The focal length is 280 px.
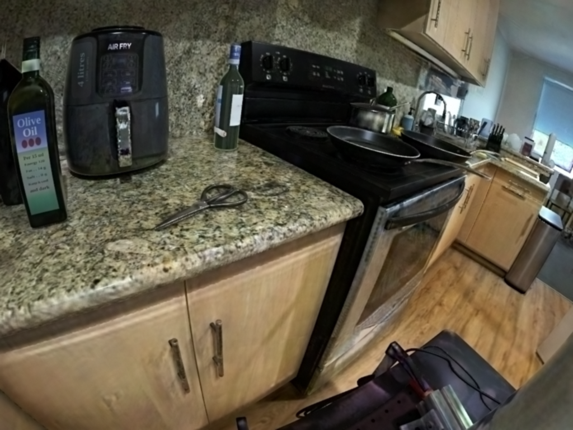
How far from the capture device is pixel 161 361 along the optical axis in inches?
18.50

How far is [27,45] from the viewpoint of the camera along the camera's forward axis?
0.23m

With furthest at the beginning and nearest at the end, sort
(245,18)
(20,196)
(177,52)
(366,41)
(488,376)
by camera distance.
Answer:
(366,41) > (245,18) > (177,52) > (20,196) > (488,376)

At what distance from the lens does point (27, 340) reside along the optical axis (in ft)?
0.85

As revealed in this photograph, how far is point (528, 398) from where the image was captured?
0.09 metres

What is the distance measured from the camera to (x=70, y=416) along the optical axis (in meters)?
0.36

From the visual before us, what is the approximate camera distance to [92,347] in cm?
34.7

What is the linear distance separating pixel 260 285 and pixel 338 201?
0.791ft

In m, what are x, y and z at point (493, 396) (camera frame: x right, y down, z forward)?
(0.342, 0.299, 0.313)

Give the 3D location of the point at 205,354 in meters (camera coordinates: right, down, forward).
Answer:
(-0.177, 0.303, 0.552)

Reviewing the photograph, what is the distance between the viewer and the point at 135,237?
391 millimetres

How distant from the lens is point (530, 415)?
8.3cm

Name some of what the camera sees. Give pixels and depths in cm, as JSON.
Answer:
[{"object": "black air fryer", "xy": [102, 132], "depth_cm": 47.9}, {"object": "dark glass oil bottle", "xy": [37, 104], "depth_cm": 27.7}, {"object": "oven", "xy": [380, 274], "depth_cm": 77.7}, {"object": "green glass bottle", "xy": [222, 128], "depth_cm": 76.6}, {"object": "black frying pan", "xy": [392, 148], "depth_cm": 84.2}]

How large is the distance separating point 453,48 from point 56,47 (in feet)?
6.13

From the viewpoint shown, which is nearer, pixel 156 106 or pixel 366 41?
pixel 156 106

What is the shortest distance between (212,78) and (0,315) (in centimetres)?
87.9

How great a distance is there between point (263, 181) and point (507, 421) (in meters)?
0.61

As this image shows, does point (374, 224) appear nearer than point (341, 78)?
Yes
